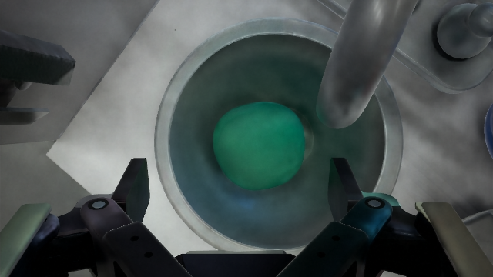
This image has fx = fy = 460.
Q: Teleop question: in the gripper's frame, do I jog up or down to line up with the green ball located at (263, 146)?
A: Down.
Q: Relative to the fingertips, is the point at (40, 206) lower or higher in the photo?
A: Lower.
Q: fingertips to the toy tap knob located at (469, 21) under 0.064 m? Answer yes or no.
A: No.
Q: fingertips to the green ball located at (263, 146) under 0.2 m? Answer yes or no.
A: Yes.
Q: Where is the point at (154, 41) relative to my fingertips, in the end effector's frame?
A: 0.060 m to the left, 0.030 m up, 0.132 m forward.
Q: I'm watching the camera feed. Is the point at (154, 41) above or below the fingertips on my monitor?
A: Above.
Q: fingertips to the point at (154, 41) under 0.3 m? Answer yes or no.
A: Yes.
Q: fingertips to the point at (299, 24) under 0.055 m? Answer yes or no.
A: No.
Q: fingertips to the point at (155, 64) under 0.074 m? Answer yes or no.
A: No.
